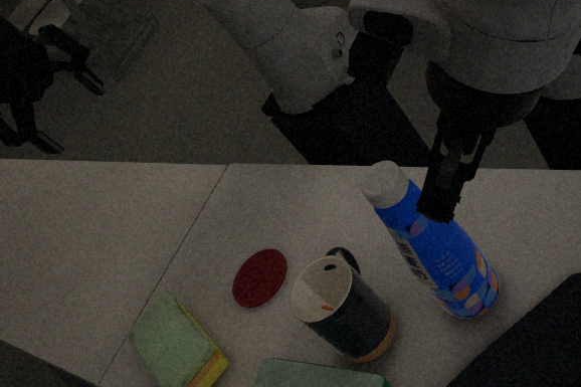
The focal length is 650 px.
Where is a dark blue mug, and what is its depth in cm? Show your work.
Location: (361, 338)
Opposite edges: (308, 264), (376, 357)
Apparent size = √((376 − 308)² + (357 − 264)²) = 115 px
Physical size ≈ 12.5 cm
Depth = focal length × physical size / apparent size = 650 × 12.5 / 115 = 70.7 cm
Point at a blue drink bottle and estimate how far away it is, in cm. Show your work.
Location: (471, 274)
Opposite edges: (412, 272), (466, 231)
Apparent size = √((466 − 412)² + (272 − 231)²) = 68 px
Physical size ≈ 6.6 cm
Depth = focal length × physical size / apparent size = 650 × 6.6 / 68 = 63.1 cm
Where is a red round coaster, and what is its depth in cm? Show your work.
Location: (269, 276)
Opposite edges: (236, 301), (283, 254)
Apparent size = √((283 − 236)² + (301 − 254)²) = 66 px
Physical size ≈ 9.0 cm
Depth = focal length × physical size / apparent size = 650 × 9.0 / 66 = 88.6 cm
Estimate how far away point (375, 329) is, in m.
0.695
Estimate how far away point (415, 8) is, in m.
0.360
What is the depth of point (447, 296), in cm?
64.9
